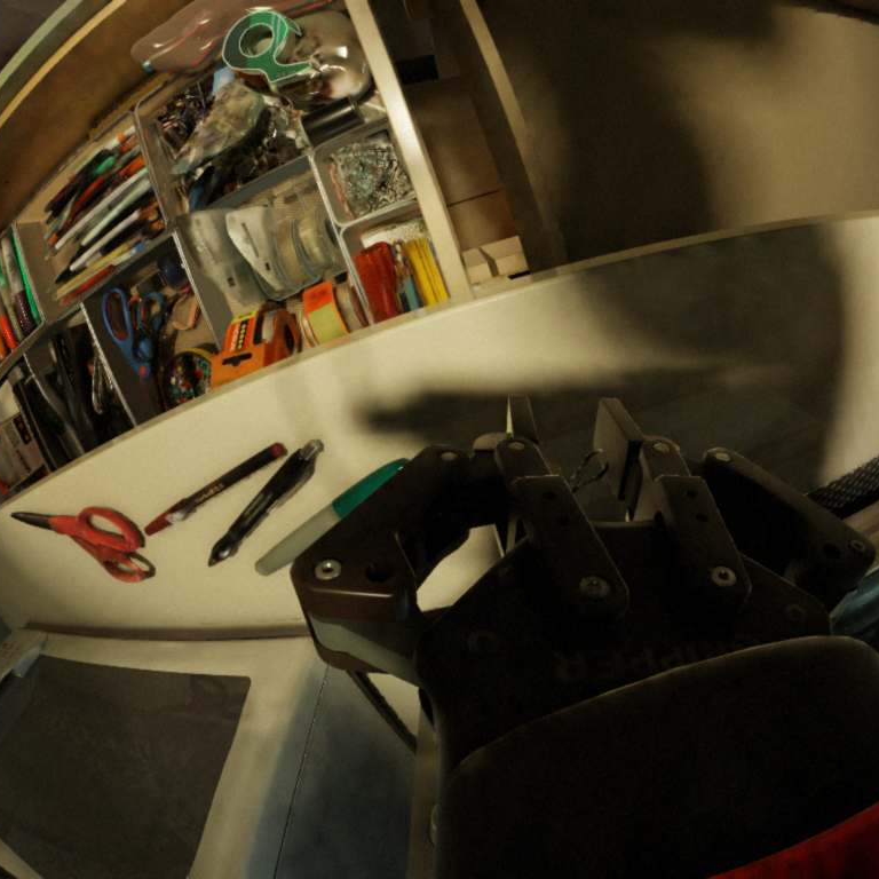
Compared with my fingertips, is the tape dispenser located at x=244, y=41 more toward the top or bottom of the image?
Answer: The tape dispenser located at x=244, y=41 is nearer the top of the image than the fingertips.
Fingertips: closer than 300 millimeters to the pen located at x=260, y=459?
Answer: Yep.
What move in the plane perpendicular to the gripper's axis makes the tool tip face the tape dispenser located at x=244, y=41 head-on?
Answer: 222 millimeters to the left and 252 millimeters up, roughly.
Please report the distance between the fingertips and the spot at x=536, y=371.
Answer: The gap is 68 millimeters.
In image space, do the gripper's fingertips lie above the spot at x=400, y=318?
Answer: Nope.
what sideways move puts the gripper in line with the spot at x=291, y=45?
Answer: 183 millimeters to the left, roughly.
